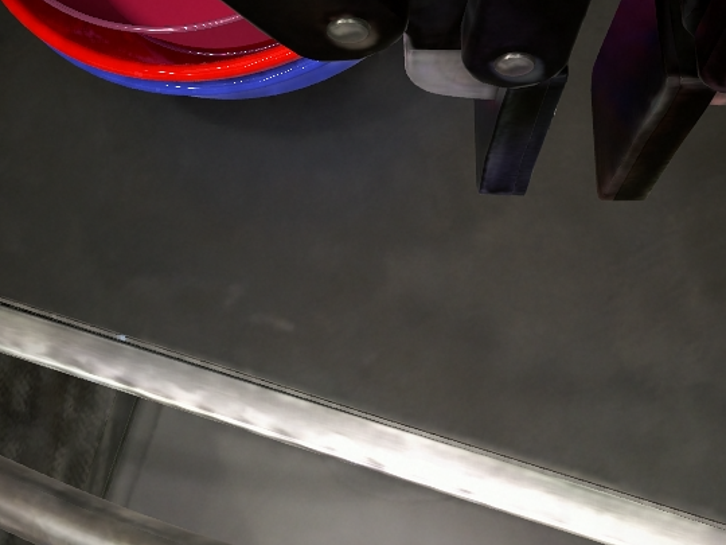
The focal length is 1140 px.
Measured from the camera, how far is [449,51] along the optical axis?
13.2 cm

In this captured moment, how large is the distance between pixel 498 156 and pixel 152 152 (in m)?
0.200

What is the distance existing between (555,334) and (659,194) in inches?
1.82

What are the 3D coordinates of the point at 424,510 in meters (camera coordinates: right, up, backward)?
(0.061, -0.236, -1.134)

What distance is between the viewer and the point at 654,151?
14.8 centimetres

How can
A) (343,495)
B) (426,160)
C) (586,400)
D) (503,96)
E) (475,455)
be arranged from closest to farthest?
(503,96)
(586,400)
(426,160)
(475,455)
(343,495)

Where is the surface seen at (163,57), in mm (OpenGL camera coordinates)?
(-56, 60, -321)

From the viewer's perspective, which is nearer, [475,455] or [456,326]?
[456,326]

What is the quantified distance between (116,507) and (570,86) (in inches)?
8.60

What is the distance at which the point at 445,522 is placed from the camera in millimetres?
1126

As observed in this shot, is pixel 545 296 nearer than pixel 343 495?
Yes

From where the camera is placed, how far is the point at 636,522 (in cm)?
32.2

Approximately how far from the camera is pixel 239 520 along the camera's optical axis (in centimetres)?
117.2

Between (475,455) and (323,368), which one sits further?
(475,455)

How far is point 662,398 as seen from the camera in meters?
0.286

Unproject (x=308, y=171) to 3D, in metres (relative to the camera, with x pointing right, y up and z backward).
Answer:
(-0.015, 0.028, -0.323)

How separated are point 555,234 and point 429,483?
8.7 cm

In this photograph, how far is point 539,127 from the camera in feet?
0.472

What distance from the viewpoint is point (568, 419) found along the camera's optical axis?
0.290 meters

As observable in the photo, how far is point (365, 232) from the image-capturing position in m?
0.314

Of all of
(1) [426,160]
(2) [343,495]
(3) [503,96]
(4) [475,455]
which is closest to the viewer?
(3) [503,96]

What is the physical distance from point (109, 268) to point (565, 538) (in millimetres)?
854

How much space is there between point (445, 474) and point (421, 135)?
10.0cm
